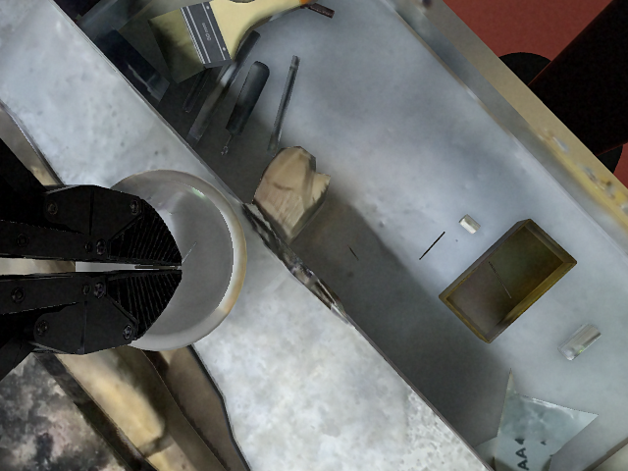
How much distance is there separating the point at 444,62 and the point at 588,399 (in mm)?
395

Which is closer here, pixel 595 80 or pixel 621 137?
pixel 595 80

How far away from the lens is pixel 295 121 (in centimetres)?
46.5

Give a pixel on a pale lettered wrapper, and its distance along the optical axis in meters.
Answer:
(530, 417), 0.415 meters

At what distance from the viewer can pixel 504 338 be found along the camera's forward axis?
42.5cm

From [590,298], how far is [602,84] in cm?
26.4

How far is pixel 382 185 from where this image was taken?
449 millimetres

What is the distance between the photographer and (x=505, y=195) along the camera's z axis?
1.431 ft

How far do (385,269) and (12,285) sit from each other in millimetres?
385

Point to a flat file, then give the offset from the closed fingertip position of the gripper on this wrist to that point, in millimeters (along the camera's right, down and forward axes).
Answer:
[281,121], offset (38, -154, 271)

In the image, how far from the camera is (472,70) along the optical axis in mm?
421

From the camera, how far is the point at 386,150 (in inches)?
17.79

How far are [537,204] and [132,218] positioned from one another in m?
0.425

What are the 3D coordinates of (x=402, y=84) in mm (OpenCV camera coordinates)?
(103, -176, 456)

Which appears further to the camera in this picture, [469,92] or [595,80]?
[595,80]

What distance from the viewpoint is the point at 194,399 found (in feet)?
0.727

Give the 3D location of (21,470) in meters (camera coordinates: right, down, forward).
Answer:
(-0.148, 0.119, 0.188)

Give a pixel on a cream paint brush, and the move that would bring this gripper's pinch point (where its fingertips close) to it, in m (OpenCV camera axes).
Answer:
(221, 24), offset (-0.031, -0.266, 0.259)

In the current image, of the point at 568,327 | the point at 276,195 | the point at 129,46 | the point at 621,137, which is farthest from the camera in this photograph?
the point at 621,137

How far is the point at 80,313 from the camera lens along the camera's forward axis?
116 millimetres
